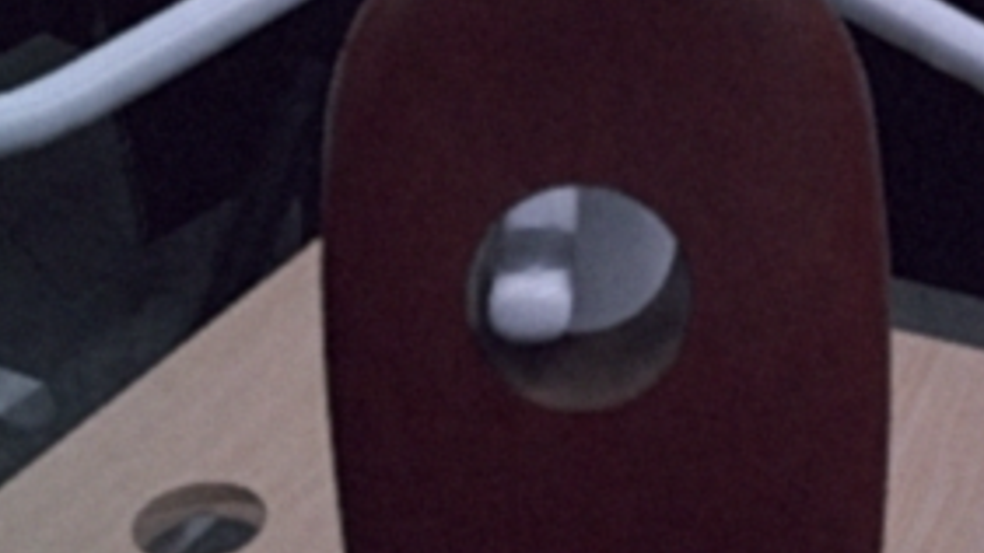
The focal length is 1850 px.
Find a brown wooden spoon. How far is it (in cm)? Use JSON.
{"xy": [653, 533], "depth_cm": 7.8}
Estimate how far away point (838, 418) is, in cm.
7.8
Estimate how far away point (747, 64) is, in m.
0.076
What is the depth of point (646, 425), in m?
0.077
